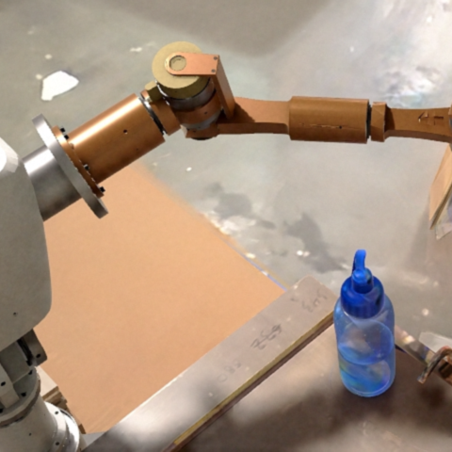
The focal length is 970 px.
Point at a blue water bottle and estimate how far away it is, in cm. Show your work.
Pixel: (373, 363)
Endpoints: (337, 348), (394, 343)
Size in the image = √((394 − 337)² + (348 − 343)²) = 57 px
Physical size ≈ 9.1 cm
Distance from the camera = focal length × physical size ÷ size in the image = 970 × 9.1 ÷ 57 = 154.9 cm
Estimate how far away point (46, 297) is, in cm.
137.5
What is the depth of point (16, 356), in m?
1.430
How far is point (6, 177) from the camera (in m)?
1.216
